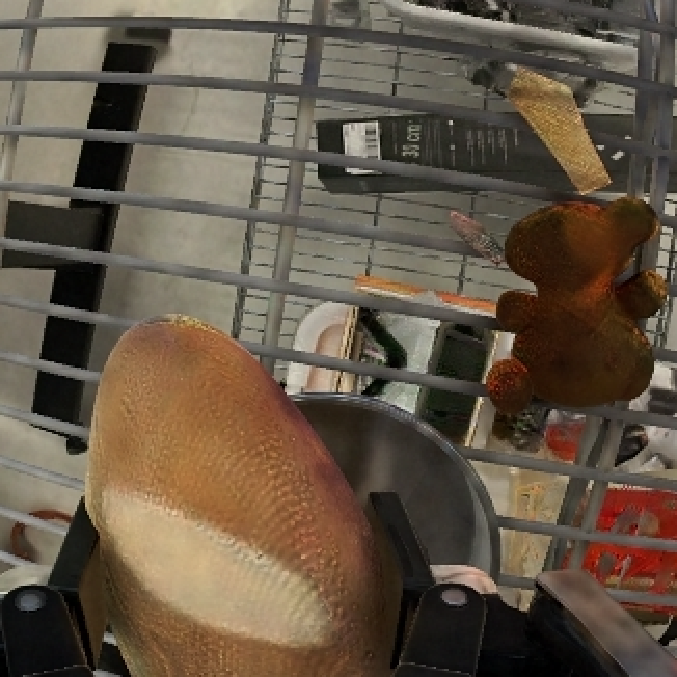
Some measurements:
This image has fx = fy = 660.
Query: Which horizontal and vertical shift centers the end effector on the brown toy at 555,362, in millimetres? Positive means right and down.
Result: 82, -32
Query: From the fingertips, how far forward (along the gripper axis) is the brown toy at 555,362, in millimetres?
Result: 18
